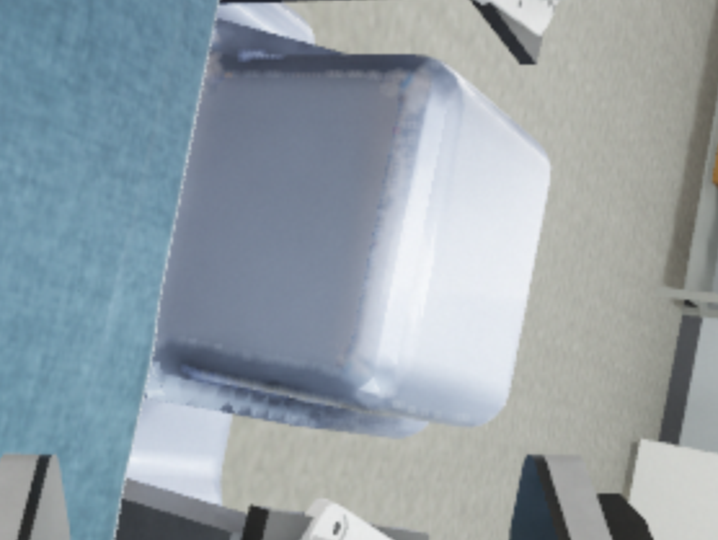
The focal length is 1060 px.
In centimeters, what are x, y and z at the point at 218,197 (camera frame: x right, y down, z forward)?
(-8.7, -4.4, 65.2)

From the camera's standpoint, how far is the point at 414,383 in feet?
2.002

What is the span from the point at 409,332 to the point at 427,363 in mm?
31

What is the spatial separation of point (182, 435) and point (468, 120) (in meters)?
0.543

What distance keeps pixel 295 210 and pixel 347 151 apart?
0.046 metres

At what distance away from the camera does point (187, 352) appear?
25.47 inches

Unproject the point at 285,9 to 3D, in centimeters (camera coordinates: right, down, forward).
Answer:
(-7.7, -26.4, 109.6)

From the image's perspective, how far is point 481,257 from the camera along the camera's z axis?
66.7 centimetres

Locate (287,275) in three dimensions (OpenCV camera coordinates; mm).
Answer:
(-42, 3, 617)

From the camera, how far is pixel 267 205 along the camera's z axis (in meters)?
0.633

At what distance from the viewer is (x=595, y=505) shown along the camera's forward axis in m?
0.136

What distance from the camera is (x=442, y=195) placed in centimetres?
61.1

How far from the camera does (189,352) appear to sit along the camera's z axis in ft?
2.119

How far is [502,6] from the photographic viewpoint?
2.266 ft

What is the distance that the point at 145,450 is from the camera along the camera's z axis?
3.278 feet
